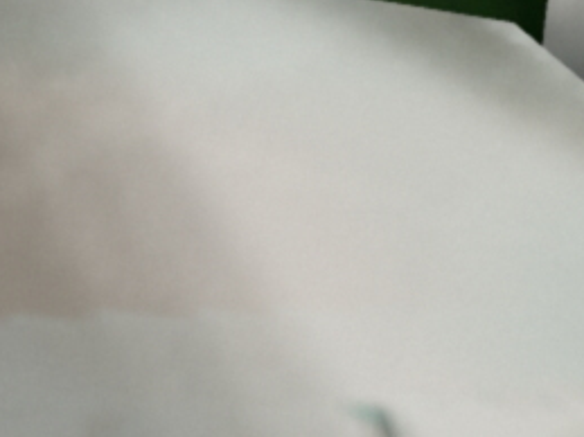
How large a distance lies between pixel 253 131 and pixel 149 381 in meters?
0.028

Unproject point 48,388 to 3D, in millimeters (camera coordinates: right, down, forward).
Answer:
(-10, 7, 30)

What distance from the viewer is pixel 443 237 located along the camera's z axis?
0.048 metres

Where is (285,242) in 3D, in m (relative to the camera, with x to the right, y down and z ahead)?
(-0.001, 0.001, 0.044)

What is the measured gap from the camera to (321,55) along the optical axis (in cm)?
7.5

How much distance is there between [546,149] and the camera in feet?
0.212

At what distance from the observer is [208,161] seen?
5.1cm

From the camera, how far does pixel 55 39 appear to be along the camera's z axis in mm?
64

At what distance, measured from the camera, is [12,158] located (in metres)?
0.046

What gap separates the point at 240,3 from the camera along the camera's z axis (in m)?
0.085

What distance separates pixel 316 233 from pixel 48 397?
0.067ft

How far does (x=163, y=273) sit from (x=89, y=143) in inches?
0.60

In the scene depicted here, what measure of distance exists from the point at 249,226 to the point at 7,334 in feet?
0.054

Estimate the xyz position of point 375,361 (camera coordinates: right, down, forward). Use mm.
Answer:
(4, 7, 36)

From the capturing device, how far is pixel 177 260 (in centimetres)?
4.0

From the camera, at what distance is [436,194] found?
0.053 meters

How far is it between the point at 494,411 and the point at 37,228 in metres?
0.026
